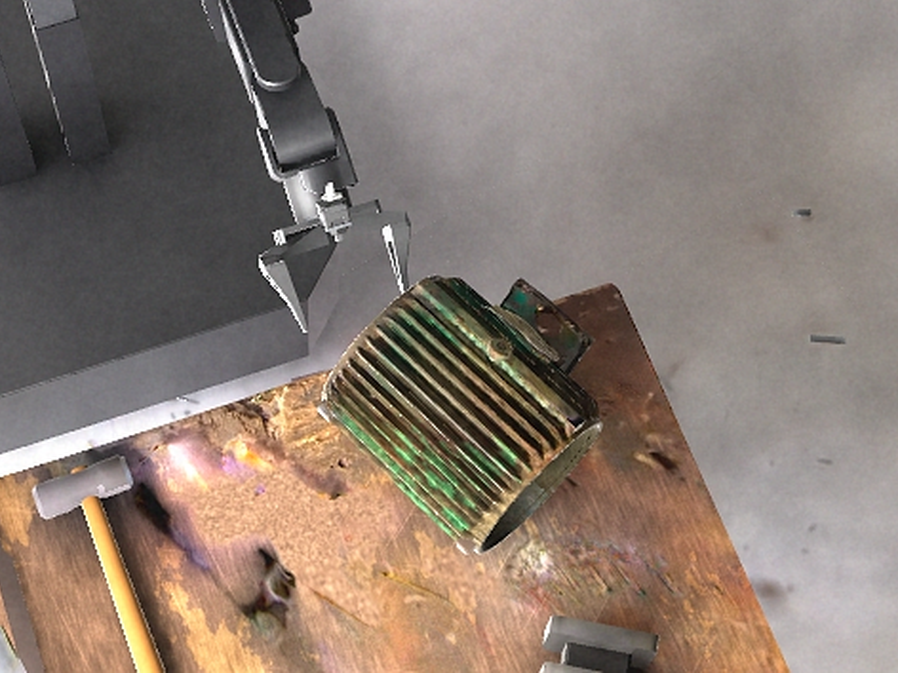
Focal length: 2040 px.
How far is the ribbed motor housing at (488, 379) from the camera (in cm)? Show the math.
Actual size ~ 23.3 cm
Opposite edges: (392, 480), (557, 308)
Size in pixels = sqrt((557 - 392)**2 + (480 - 308)**2) = 238 px
Distance from the camera = focal length * actual size / size in pixels = 2040 * 23.3 / 238 = 199.7 cm
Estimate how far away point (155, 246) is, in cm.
249.2
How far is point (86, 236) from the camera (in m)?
2.497
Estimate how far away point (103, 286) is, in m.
2.473
